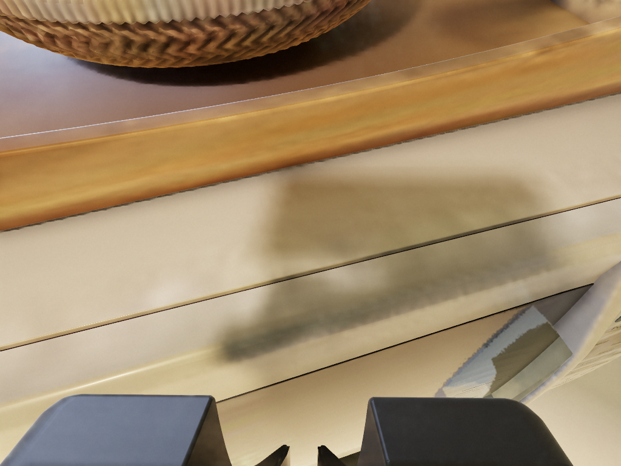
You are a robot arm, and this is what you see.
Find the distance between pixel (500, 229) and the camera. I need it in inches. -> Estimated at 5.9 inches.
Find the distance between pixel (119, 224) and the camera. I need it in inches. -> Estimated at 6.0 inches.
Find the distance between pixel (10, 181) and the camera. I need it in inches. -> Estimated at 4.8 inches.
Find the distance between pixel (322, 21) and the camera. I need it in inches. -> Estimated at 6.5 inches.
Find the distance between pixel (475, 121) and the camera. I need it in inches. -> Estimated at 7.2 inches.
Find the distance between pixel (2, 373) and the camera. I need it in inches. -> Estimated at 4.5 inches.
